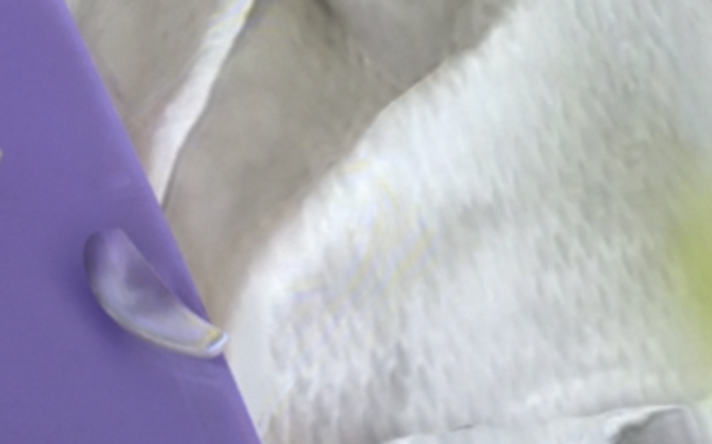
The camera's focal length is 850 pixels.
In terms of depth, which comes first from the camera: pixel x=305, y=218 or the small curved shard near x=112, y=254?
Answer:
small curved shard near x=112, y=254
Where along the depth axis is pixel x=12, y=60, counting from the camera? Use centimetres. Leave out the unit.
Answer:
19.4
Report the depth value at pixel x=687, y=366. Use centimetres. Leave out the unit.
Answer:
31.3
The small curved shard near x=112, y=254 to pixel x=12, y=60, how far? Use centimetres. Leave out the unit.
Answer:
5.9
